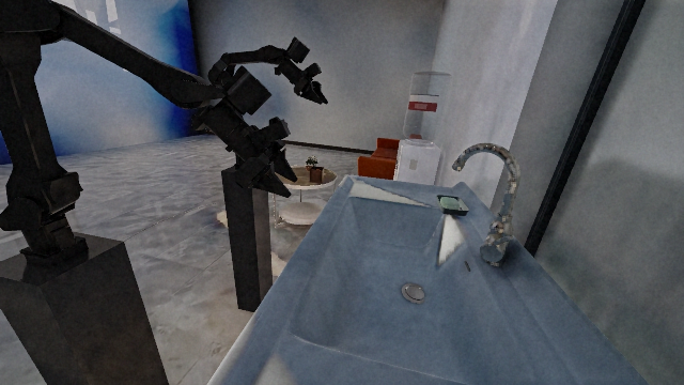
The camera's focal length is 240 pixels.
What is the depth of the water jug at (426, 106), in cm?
161.5
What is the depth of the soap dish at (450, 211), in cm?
81.6
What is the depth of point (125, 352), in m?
0.571
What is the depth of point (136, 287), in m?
0.576
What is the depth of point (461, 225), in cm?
73.3
